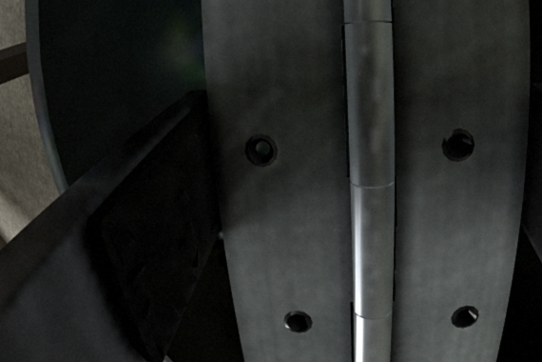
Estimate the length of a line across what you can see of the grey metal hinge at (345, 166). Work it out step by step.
Actual span ≈ 5.6 cm
Edge pixels: (215, 173), (526, 158)
Span in the image = √((526 - 215)² + (173 - 158)²) = 311 px
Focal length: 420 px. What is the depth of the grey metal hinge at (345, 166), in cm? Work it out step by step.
Depth = focal length × actual span / span in the image = 420 × 5.6 / 311 = 7.6 cm
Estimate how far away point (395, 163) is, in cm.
7.1
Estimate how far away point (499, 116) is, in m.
0.068
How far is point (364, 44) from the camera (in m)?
0.062
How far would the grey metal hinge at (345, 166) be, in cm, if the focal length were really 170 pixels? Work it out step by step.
Depth = focal length × actual span / span in the image = 170 × 5.6 / 311 = 3.1 cm
